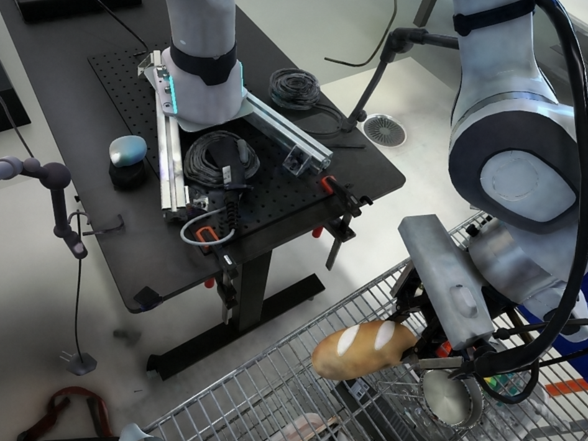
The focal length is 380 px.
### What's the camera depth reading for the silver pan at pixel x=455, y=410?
about 0.60 m

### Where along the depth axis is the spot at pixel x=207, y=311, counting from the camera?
about 1.36 m

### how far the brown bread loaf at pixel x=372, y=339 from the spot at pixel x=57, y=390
about 1.11 m

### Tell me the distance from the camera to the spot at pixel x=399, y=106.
about 2.21 m

